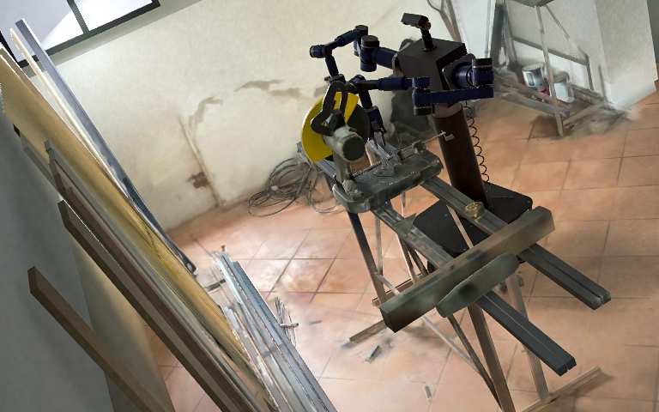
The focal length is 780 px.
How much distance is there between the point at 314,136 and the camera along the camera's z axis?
3.275 metres

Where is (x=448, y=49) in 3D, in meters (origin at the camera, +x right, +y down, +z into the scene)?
(0.540, -0.711, 3.563)

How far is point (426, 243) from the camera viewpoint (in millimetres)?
2955

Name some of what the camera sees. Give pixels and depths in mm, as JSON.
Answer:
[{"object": "saw", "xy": [345, 133], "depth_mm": 3131}, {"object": "dark grey-green rounded bar", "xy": [453, 303], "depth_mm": 2535}, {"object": "coiled cables", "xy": [293, 192], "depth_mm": 5566}, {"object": "grey steel rail", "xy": [574, 285], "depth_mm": 2510}]

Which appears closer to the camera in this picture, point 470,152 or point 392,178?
point 392,178

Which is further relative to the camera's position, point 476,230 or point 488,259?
point 476,230

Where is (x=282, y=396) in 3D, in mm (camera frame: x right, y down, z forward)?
(-233, 951, 3909)

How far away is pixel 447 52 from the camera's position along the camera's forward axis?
3533 mm

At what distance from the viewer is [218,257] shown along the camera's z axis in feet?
17.083

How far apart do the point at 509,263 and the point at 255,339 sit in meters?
2.091

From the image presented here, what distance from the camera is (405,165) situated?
3.384 m

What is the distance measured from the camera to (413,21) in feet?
11.554

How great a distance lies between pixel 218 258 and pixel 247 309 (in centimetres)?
69.0

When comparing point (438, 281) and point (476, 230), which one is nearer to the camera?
point (438, 281)

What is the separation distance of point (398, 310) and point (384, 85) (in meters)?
1.138

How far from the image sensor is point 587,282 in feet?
8.196

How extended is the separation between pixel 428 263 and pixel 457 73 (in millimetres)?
1181

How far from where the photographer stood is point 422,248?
115.70 inches
